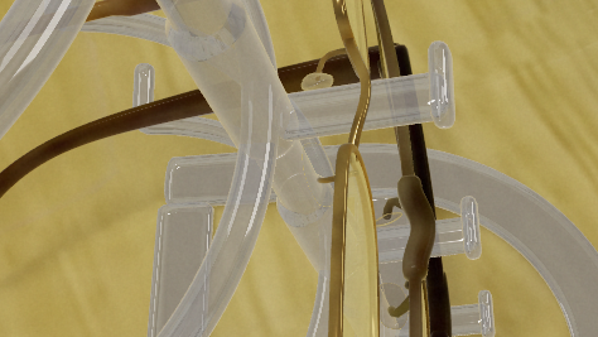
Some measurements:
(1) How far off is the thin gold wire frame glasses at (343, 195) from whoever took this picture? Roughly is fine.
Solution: 5 inches
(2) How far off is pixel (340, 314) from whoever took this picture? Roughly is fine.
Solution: 5 inches
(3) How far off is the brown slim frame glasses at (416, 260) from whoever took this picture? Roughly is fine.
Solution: 8 inches
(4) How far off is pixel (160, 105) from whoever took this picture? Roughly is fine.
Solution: 11 inches
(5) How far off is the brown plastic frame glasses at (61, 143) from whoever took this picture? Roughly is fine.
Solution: 11 inches
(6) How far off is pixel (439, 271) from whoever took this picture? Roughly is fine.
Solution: 10 inches
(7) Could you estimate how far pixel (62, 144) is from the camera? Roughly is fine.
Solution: 11 inches
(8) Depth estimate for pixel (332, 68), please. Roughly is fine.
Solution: 11 inches
